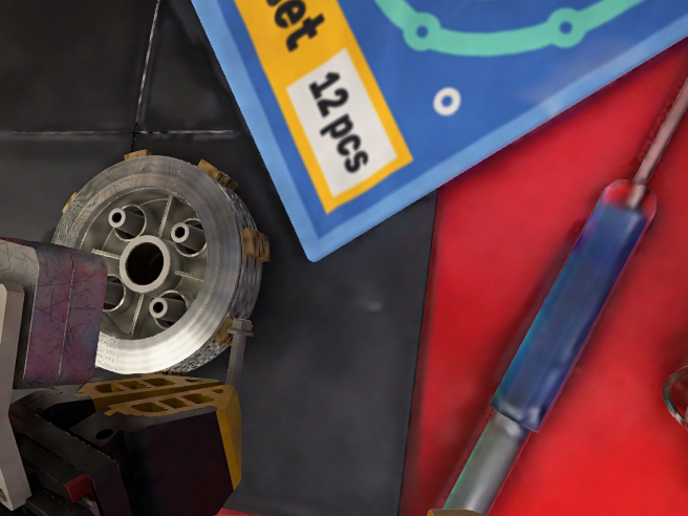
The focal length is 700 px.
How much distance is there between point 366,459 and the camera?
1.052 ft

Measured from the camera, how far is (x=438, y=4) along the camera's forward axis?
1.139ft

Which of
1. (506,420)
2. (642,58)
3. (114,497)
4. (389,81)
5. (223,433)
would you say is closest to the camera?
(114,497)

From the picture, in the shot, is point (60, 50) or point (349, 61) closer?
point (349, 61)

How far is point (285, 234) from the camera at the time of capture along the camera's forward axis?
353 millimetres

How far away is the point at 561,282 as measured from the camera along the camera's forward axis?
296mm

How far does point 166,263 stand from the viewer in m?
0.339

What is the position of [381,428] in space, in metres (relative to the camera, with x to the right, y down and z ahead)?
(0.017, 0.079, 0.321)

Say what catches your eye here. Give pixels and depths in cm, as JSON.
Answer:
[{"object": "long silver bolt", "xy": [238, 348], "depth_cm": 29.8}, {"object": "blue handled screwdriver", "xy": [519, 398], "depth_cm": 28.8}]

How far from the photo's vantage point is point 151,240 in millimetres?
344

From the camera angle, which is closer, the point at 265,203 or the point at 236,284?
the point at 236,284

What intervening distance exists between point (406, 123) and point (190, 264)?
0.128m

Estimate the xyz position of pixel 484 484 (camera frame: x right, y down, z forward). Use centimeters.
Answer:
(5.8, 9.3, 28.7)

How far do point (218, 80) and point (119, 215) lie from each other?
0.093 meters

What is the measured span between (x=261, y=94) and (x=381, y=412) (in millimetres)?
173

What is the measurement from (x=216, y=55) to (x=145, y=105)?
0.052 metres

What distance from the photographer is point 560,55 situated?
32.4 cm

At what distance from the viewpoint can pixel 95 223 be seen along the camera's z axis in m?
0.356
